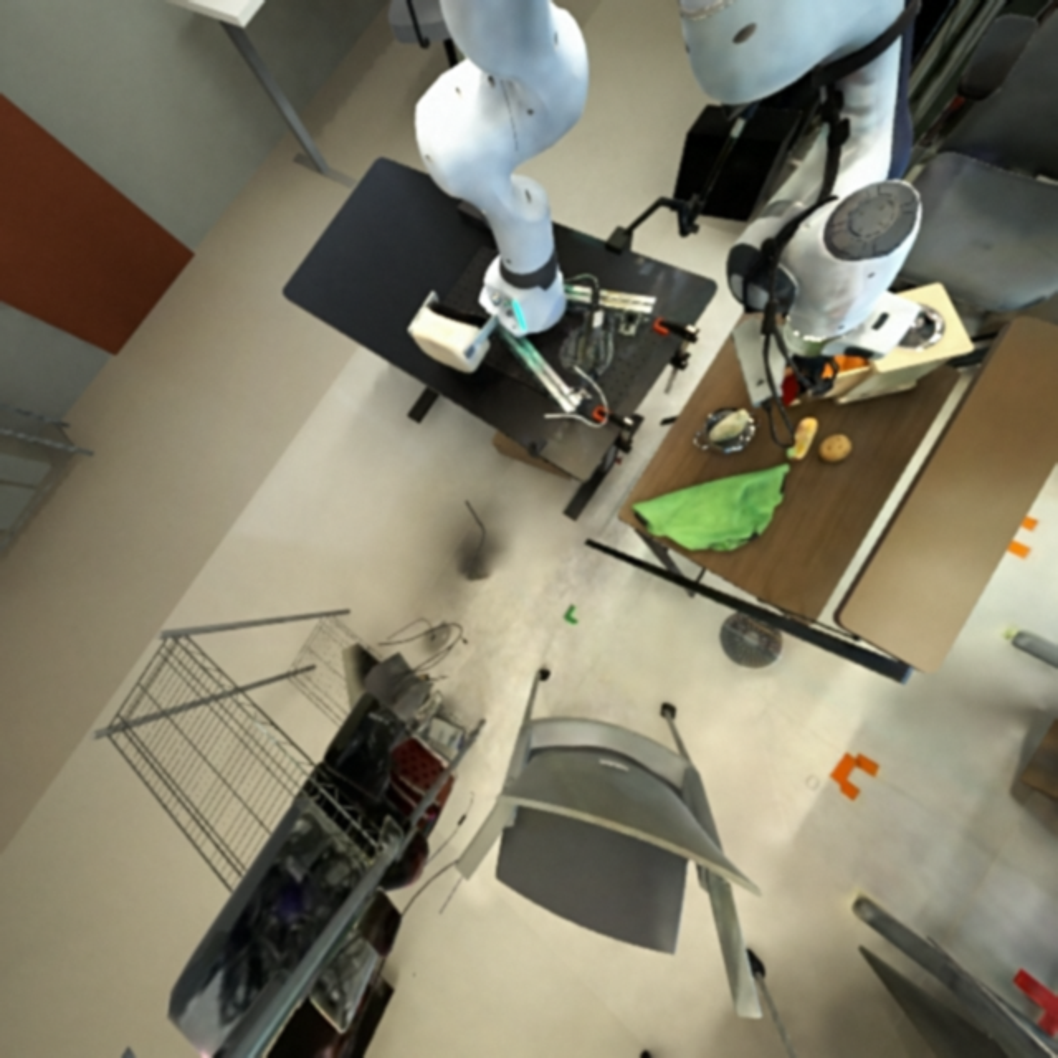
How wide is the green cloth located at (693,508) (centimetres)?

15.4 centimetres.

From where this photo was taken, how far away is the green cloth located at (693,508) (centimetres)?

70.6 centimetres.

